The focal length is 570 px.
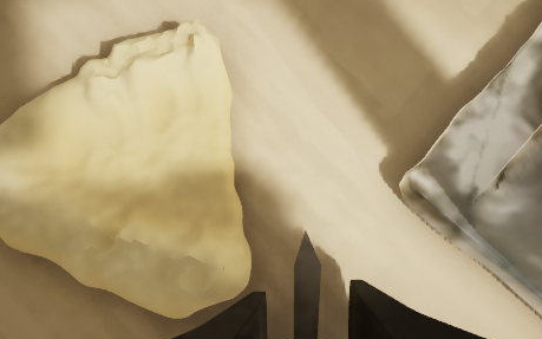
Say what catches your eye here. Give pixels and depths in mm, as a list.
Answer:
- yellow plaster dental mold (66, 173): 131 mm

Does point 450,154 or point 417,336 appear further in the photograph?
point 450,154

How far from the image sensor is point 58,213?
0.401 feet

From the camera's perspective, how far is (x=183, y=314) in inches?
4.77

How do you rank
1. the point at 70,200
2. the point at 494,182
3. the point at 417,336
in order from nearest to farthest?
the point at 417,336 < the point at 494,182 < the point at 70,200

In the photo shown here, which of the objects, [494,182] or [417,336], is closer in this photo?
[417,336]

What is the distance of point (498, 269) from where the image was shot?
0.384ft

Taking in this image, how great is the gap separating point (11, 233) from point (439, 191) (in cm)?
9.2

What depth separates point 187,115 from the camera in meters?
0.13

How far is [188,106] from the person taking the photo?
0.437 ft

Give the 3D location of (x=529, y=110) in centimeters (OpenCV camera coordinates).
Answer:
(5.7, -1.3, 12.2)

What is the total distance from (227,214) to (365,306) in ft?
0.15

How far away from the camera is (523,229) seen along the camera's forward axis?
0.10 metres

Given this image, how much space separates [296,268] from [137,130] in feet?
0.16

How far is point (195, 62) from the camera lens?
0.415 ft

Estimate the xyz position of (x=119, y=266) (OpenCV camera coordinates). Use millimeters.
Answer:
(-29, 19, 113)

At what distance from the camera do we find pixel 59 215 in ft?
0.40
